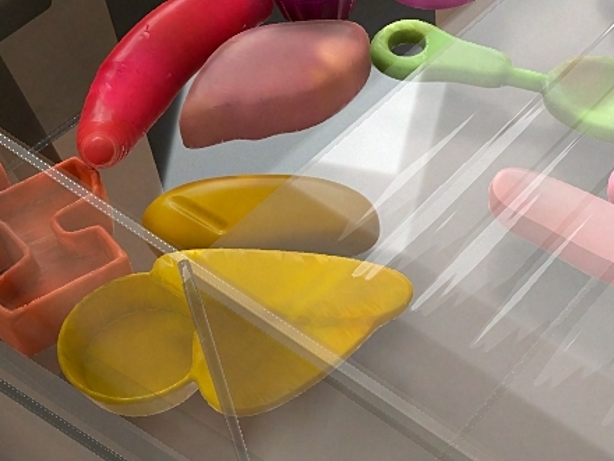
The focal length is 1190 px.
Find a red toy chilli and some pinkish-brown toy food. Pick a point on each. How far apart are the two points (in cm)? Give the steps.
Red toy chilli: pixel (186, 30), depth ≈ 35.4 cm
Pinkish-brown toy food: pixel (232, 98), depth ≈ 34.3 cm
Gap across the image ≈ 2.7 cm
Depth gap = 35.4 - 34.3 = 1.1 cm
Straight-line distance = √(gap across the image² + depth gap²) = √(2.7² + 1.1²) = 2.9 cm
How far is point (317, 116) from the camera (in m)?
0.352
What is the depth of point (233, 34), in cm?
36.8
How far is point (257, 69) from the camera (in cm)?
35.0
